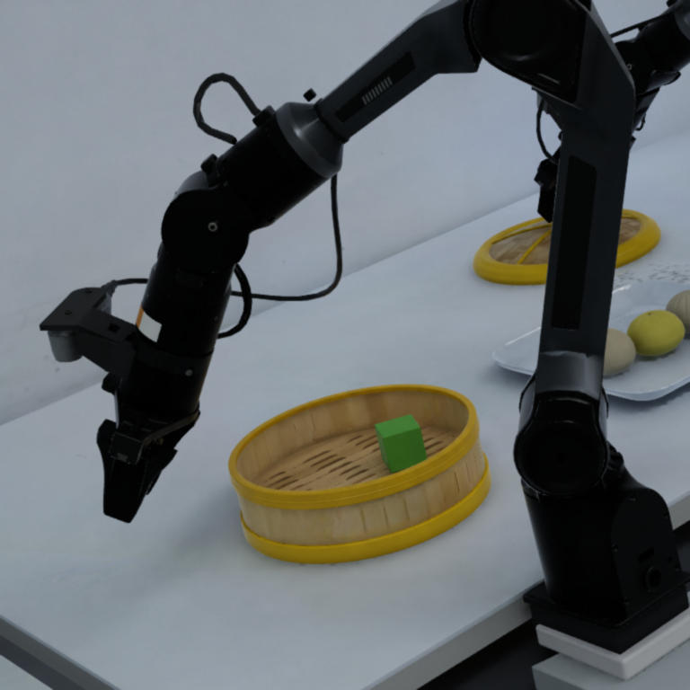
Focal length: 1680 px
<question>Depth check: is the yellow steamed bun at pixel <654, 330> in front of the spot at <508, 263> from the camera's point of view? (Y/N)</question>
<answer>Y</answer>
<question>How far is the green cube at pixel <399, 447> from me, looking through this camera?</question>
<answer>The green cube at pixel <399, 447> sits about 1.39 meters away.</answer>
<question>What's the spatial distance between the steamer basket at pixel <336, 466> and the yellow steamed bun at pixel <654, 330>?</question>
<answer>About 0.33 meters.</answer>
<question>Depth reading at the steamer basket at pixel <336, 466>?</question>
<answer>Roughly 1.43 meters from the viewpoint.</answer>
